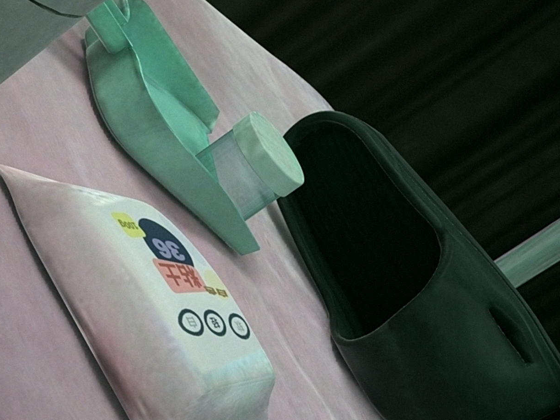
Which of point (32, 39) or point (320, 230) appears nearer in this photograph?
point (32, 39)

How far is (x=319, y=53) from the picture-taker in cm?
164.4

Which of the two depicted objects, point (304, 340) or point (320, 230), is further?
point (320, 230)

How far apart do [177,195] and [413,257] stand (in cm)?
17.6

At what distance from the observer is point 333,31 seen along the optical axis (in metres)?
1.643

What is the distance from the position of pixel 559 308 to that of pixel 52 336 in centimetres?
103.1

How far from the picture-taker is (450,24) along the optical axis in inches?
62.52

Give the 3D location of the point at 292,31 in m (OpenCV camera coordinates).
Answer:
(0.013, -0.182, 1.664)

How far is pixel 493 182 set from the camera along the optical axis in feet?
5.269

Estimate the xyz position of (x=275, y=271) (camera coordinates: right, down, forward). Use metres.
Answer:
(-0.002, 0.037, 0.966)

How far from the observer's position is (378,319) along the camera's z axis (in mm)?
996

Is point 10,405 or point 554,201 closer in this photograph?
point 10,405

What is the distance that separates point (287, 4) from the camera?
1672 mm

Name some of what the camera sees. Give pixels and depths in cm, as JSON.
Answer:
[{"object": "white pack", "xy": [125, 285], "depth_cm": 66.5}, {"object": "green dustpan", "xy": [135, 69], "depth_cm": 84.9}]

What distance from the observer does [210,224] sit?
89.0 centimetres

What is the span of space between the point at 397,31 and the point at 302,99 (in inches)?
13.24

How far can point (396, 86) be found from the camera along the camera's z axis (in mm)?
1598
